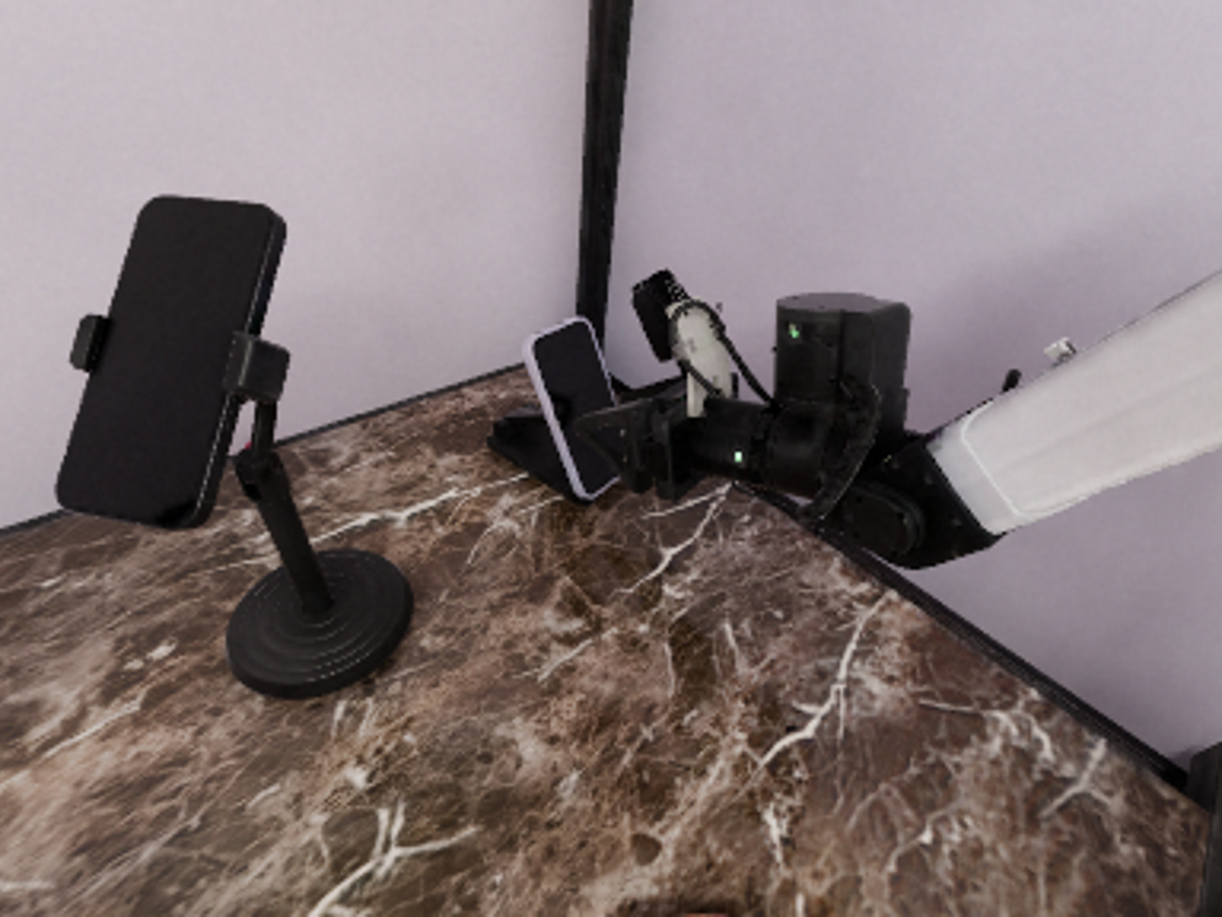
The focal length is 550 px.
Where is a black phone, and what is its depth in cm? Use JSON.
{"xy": [173, 259], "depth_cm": 24.5}
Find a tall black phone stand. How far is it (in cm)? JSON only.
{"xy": [307, 632], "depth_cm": 35.8}
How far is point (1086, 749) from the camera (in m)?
0.389
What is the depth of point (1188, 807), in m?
0.367
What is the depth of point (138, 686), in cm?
33.8
